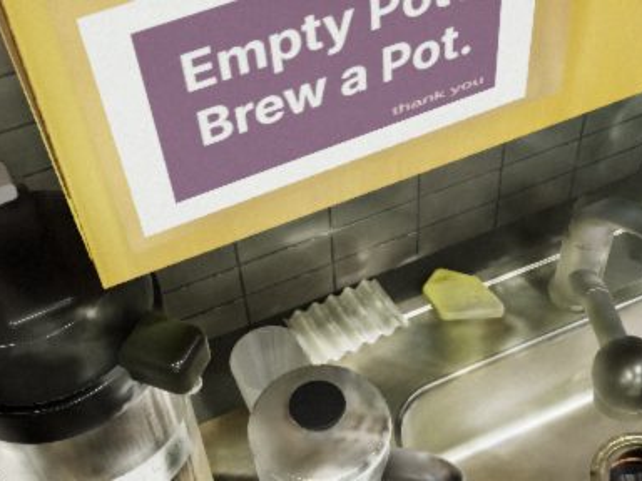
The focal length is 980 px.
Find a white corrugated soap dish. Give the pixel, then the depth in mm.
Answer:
(351,316), 1022 mm

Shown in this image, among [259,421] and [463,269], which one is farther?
[463,269]

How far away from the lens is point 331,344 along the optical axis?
99.8 centimetres

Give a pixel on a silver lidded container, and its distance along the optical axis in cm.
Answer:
[348, 438], 68.4 cm

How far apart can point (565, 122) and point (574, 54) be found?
21.79 inches

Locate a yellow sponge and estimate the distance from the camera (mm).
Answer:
(445,298), 1021 mm

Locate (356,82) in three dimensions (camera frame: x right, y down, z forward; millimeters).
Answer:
(16, -70, 436)

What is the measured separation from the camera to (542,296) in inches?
40.68

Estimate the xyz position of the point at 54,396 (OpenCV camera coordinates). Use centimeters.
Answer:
(-15.6, 9.1, 57.9)

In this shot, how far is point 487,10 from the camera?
17.32 inches

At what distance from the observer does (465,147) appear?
501 millimetres

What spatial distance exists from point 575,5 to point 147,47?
0.686 ft

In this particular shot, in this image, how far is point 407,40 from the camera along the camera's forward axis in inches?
17.01

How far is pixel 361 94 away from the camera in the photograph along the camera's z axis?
44.3 centimetres

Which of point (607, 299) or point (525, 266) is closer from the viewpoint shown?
point (607, 299)

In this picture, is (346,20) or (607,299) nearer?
(346,20)

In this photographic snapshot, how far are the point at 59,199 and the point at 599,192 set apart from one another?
2.301 feet

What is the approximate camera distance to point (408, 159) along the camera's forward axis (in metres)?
0.49

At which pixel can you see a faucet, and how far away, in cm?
(575, 279), 95.6 cm

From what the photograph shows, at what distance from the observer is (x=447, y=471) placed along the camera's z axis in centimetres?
70.5

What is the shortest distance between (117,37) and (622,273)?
796 millimetres
